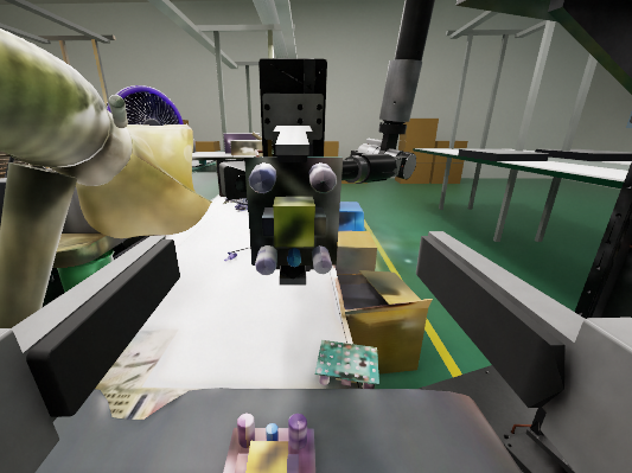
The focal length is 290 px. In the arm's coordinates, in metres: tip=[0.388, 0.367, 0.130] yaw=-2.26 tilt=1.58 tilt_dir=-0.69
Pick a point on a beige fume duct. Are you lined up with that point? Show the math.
Beige fume duct: at (84, 145)
Where the gripper would land, going straight down: below the picture
Error right in the picture ≈ -0.157 m
Error up in the picture ≈ 0.148 m
Picture right, in the arm's axes = (cos(yaw), sin(yaw)) = (cos(-2.26), sin(-2.26)) = (-0.636, -0.772)
Picture up, in the arm's axes = (-sin(yaw), cos(yaw)) = (0.772, -0.636)
Move = error right × picture right + error up × picture up = -0.157 × (-0.636, -0.772) + 0.148 × (0.772, -0.636) = (0.214, 0.027) m
Target = tip + move = (0.388, 0.367) + (0.214, 0.027) = (0.602, 0.394) m
Distance to move = √(0.214² + 0.027²) = 0.216 m
Lined up (within 0.02 m)? 0.216 ≥ 0.02, so no
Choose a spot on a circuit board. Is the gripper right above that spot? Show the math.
Circuit board: at (336, 362)
Where the gripper would land, going straight down: below the picture
Error right in the picture ≈ 0.034 m
Error up in the picture ≈ 0.122 m
Picture right, in the arm's axes = (cos(yaw), sin(yaw)) = (cos(-2.26), sin(-2.26)) = (-0.636, -0.772)
Picture up, in the arm's axes = (-sin(yaw), cos(yaw)) = (0.772, -0.636)
Move = error right × picture right + error up × picture up = 0.034 × (-0.636, -0.772) + 0.122 × (0.772, -0.636) = (0.073, -0.104) m
Target = tip + move = (0.388, 0.367) + (0.073, -0.104) = (0.461, 0.263) m
Distance to move = √(0.073² + (-0.104)²) = 0.127 m
Lined up (within 0.02 m)? 0.127 ≥ 0.02, so no
